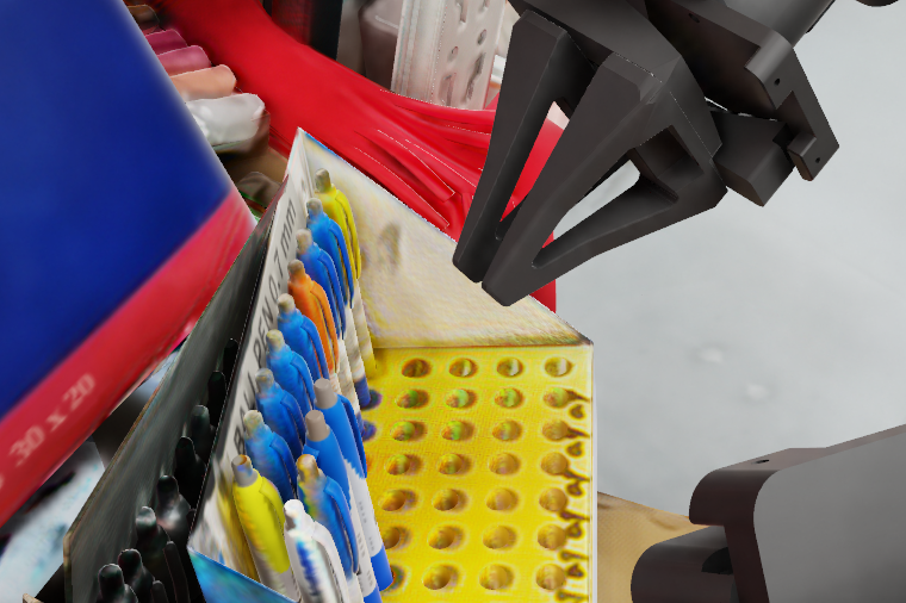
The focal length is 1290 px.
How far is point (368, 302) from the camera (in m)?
0.50
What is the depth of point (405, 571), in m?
0.43
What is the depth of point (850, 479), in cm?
15.9
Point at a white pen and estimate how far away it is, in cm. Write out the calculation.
Pixel: (311, 569)
Opposite edges: (289, 559), (334, 546)
Span in pixels = √((334 − 289)² + (559 − 546)²) = 47 px
Real span ≈ 1.2 cm
Depth = focal length × real span / span in pixels = 1290 × 1.2 / 47 = 32.9 cm
